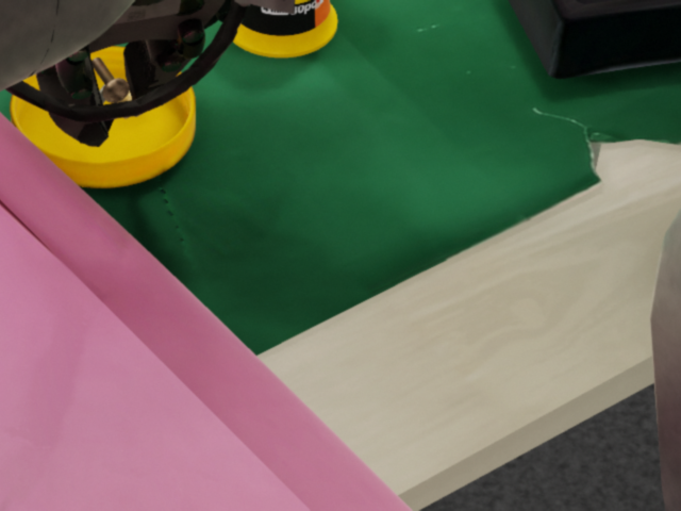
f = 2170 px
From the lens, the metal screw at (113, 92) is about 0.892 meters away.
Measured from the camera, point (219, 408) is 0.680 meters away.
The distance from the camera to point (235, 329) exceeds that to point (106, 312) by 0.144 meters.
From the lens, point (31, 98) is about 0.764 meters away.
distance from point (219, 408) to the metal screw at (113, 92) is roughly 0.248 meters
In this photo, of point (237, 324) and point (27, 487), the more distant one is point (237, 324).
